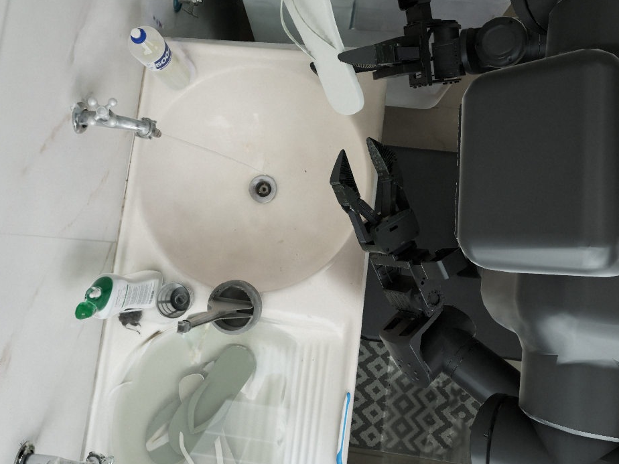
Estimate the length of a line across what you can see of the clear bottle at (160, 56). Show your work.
Physical size ≈ 5.6 cm
Edges: (148, 69), (170, 47)
Size in the image = √((170 − 148)² + (69 − 47)²) = 31 px
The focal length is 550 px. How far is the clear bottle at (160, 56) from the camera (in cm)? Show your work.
Distance from the camera = focal length × physical size / size in the image = 550 × 5.6 / 31 = 99.4 cm
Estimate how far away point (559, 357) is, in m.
0.443
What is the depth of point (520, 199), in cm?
36.0
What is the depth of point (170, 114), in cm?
112.4
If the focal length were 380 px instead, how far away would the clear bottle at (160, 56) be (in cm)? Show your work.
Distance from the camera = focal length × physical size / size in the image = 380 × 5.6 / 31 = 68.6 cm
